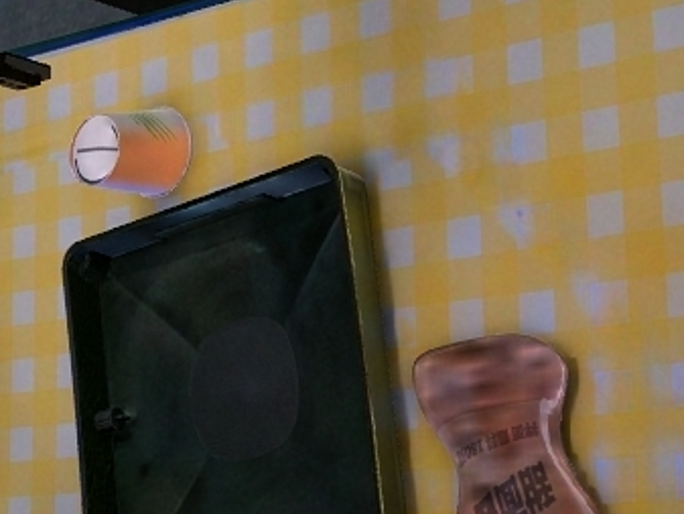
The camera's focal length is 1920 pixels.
The camera depth at the paper cup at (120,149) is 1.40 metres.
From the lens, the black tray at (187,470) is about 1.41 metres away.
The 3D distance between the black tray at (187,470) and the brown spouted pouch at (512,397) comes to 0.30 metres.
Comparing how far pixel (398,504) and pixel (31,204) are from the camera, the nearer is pixel (398,504).
When the brown spouted pouch at (512,397) and pixel (29,460) are compared by camera distance, the farther is pixel (29,460).
The z-distance from the camera to pixel (453,55) is 1.31 metres.
The image puts pixel (406,464) at a depth of 1.29 metres.
